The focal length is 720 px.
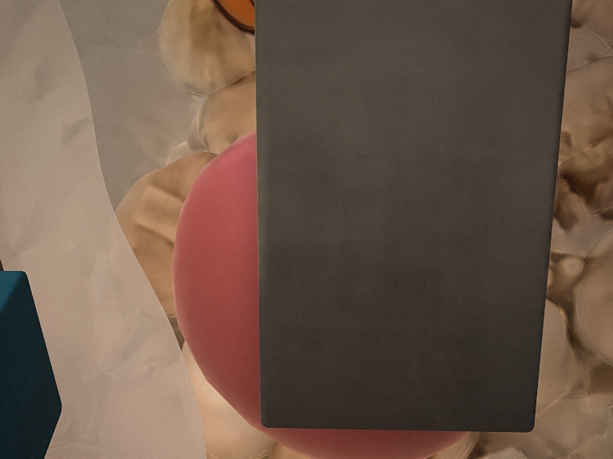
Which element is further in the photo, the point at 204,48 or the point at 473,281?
the point at 204,48

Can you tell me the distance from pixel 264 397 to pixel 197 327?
0.059 ft

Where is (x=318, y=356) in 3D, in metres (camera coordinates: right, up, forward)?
(0.001, -0.010, 0.058)

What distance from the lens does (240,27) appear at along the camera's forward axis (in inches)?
12.53

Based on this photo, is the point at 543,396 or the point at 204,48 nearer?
the point at 543,396

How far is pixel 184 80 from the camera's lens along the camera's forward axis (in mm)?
334

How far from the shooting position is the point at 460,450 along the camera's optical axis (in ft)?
0.85

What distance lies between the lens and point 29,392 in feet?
0.25

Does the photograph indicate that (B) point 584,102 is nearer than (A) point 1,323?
No

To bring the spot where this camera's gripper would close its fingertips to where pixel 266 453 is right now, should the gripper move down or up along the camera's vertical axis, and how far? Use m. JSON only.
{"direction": "down", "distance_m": 0.064}

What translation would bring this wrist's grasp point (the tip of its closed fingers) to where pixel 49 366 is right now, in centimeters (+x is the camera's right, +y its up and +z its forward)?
(-3.3, -0.3, 0.1)

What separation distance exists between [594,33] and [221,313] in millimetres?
277

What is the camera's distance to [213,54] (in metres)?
0.32

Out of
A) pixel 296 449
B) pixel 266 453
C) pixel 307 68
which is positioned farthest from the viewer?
pixel 266 453

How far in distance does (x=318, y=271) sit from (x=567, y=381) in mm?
240

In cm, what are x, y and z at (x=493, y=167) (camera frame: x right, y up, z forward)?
(1.4, 0.5, 5.4)

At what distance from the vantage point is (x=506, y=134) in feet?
0.17

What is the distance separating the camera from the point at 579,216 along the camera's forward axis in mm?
283

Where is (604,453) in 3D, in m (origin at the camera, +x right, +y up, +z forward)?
(0.104, -0.079, 0.251)

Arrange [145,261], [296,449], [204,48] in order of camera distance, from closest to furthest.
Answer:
[296,449]
[145,261]
[204,48]

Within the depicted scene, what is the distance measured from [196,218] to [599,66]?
0.857ft

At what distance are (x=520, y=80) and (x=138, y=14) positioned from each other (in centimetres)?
34.4

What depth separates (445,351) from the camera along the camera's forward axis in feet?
0.19

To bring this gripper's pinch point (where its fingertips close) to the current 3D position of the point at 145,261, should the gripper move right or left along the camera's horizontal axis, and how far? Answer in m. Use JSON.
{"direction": "left", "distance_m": 0.064}

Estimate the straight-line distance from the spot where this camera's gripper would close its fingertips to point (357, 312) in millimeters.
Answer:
25

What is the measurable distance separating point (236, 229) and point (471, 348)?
0.03 meters

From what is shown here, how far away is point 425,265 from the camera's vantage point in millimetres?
56
